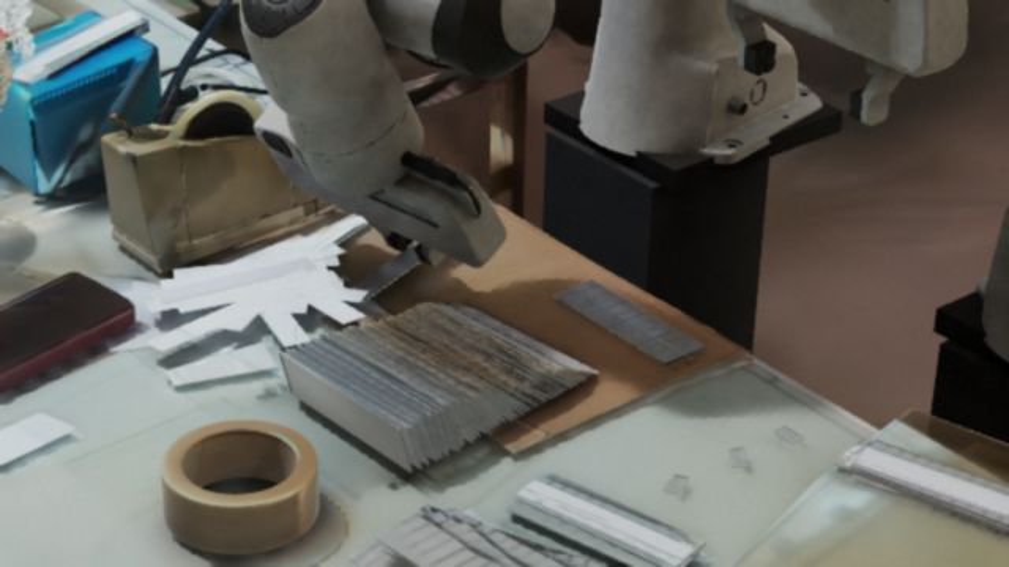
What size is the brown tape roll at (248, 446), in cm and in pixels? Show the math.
True span: about 10.0 cm
Opposite edges: (160, 487), (318, 487)
Apparent span = 318 - 160 = 158 px
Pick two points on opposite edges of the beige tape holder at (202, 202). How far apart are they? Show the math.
True span: about 16.5 cm
Opposite edges: (107, 187), (304, 219)
Apparent span = sqrt((304 - 107)^2 + (219 - 187)^2) = 200 px
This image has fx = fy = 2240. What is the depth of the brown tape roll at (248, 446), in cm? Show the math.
Depth = focal length * true span / apparent span = 2240 * 10.0 / 158 = 141.8 cm
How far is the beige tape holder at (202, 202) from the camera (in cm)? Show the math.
Depth = focal length * true span / apparent span = 2240 * 16.5 / 200 = 184.8 cm
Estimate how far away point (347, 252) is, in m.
1.771
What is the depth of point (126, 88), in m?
1.890
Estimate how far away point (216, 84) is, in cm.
198.0
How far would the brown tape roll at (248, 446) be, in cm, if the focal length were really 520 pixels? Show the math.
Depth = focal length * true span / apparent span = 520 * 10.0 / 158 = 32.9 cm
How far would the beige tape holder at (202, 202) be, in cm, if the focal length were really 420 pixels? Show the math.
Depth = focal length * true span / apparent span = 420 * 16.5 / 200 = 34.6 cm
